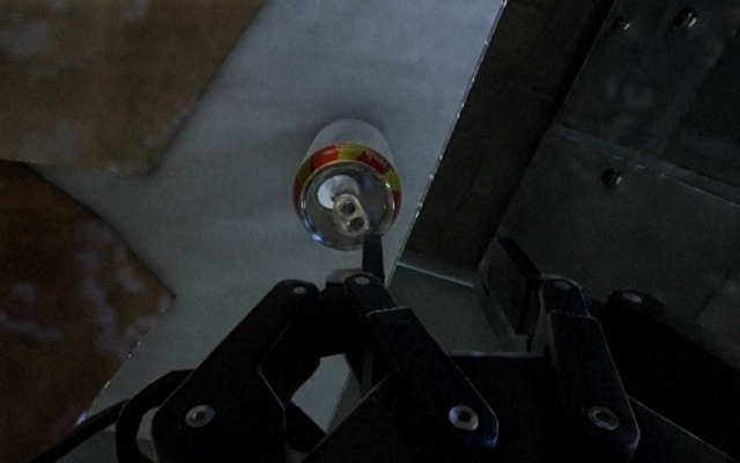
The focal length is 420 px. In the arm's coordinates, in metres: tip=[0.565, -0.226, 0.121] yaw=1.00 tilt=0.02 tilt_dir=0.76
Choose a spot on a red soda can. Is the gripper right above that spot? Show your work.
Red soda can: at (359, 190)
Going straight down, the gripper lands at: (396, 152)
Offset right in the picture ≈ -0.031 m
Offset up in the picture ≈ 0.004 m
Picture right, in the arm's axes = (cos(yaw), sin(yaw)) = (cos(1.00), sin(1.00)) = (0.540, 0.841)
Picture up, in the arm's axes = (-sin(yaw), cos(yaw)) = (-0.841, 0.540)
Move = offset right × picture right + offset up × picture up = -0.031 × (0.540, 0.841) + 0.004 × (-0.841, 0.540) = (-0.020, -0.024) m
New position = tip + move = (0.565, -0.226) + (-0.020, -0.024) = (0.545, -0.250) m
Length of the move = √((-0.020)² + (-0.024)²) = 0.031 m
Lined up (within 0.02 m)? 0.031 ≥ 0.02, so no
